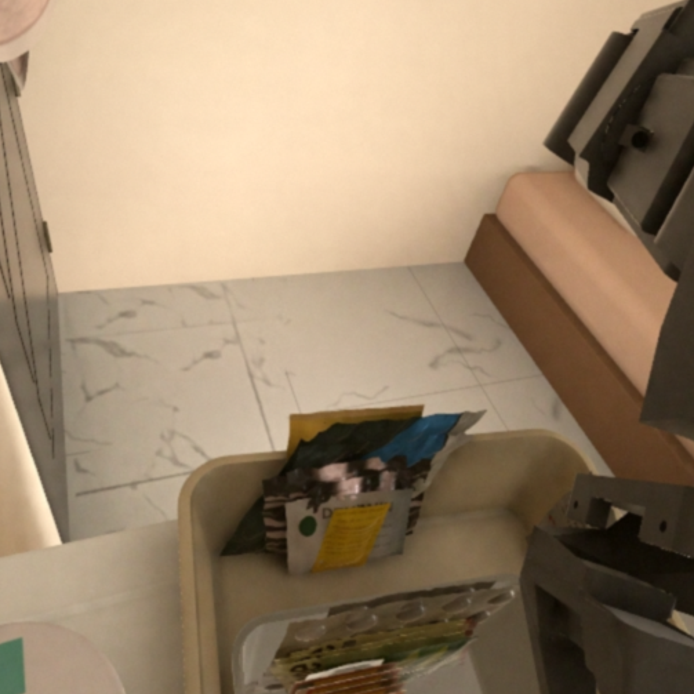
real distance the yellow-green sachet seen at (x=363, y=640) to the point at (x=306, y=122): 163.0 centimeters
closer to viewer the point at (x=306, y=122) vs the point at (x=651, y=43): the point at (x=651, y=43)
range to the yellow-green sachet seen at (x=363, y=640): 26.5 centimeters
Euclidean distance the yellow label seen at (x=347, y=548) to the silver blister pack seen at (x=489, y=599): 10.0 centimeters
